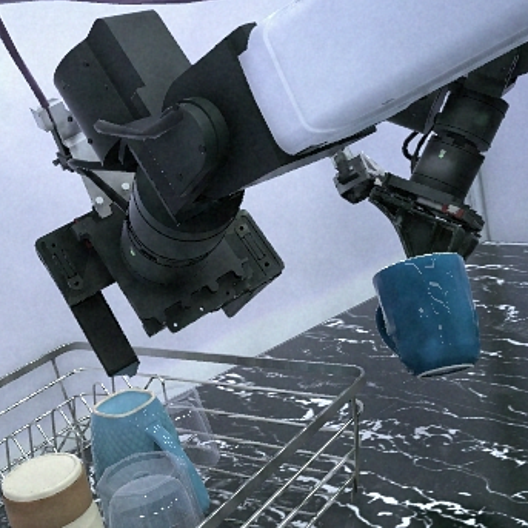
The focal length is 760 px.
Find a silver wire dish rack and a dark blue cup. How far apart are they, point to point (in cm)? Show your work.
Silver wire dish rack: pixel (253, 484), depth ≈ 52.8 cm
Dark blue cup: pixel (421, 313), depth ≈ 67.8 cm
Gap in the image plane ≈ 19.8 cm
Depth gap = 67.8 - 52.8 = 15.0 cm
Total distance = √(gap in the image plane² + depth gap²) = √(19.8² + 15.0²) = 24.8 cm
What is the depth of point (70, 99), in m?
0.421
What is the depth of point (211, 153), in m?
0.323
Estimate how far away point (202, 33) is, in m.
1.046
